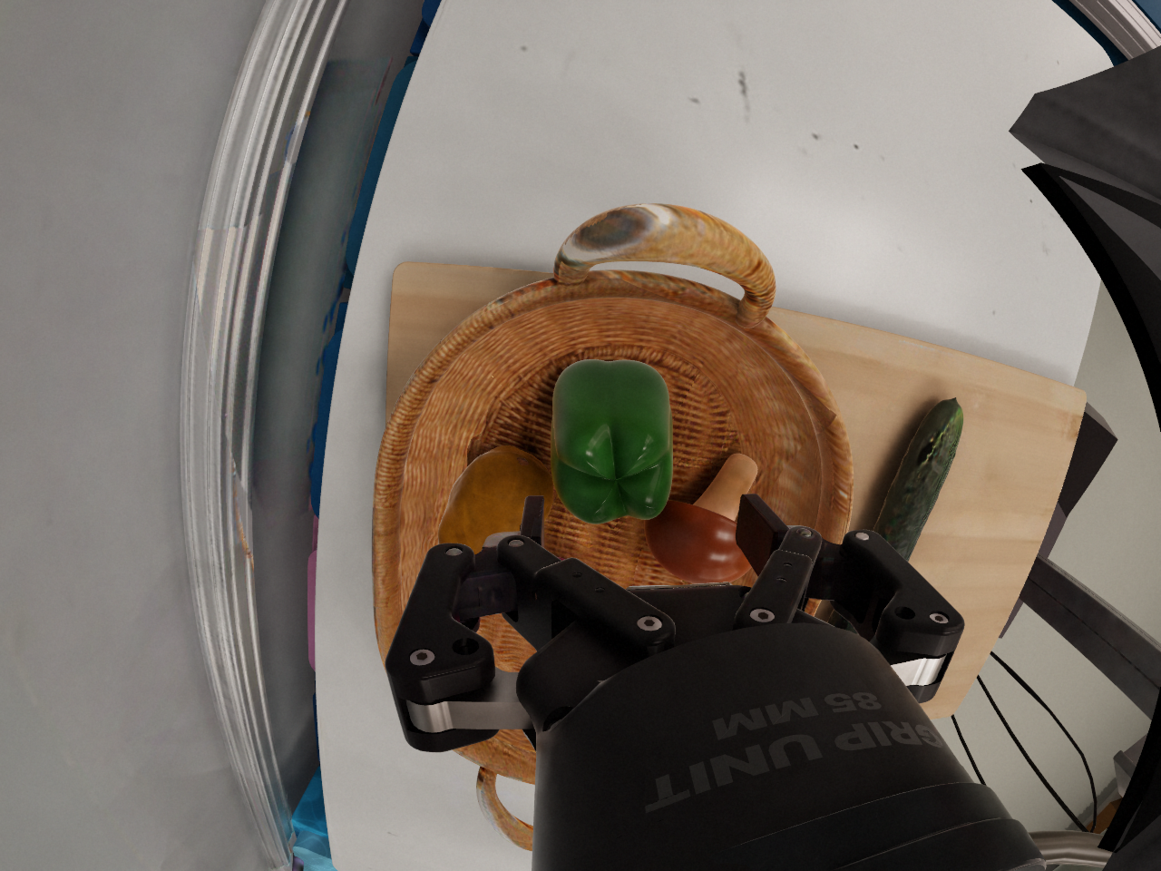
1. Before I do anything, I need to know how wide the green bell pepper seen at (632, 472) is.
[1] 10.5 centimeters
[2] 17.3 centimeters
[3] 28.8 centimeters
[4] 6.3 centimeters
[4] 6.3 centimeters
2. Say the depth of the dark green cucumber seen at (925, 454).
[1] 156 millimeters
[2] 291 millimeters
[2] 291 millimeters
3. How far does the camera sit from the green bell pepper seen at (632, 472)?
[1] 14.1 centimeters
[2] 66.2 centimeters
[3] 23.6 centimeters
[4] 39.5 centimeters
[3] 23.6 centimeters
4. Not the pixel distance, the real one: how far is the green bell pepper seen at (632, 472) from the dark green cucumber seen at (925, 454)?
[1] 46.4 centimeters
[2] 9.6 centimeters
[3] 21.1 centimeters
[3] 21.1 centimeters
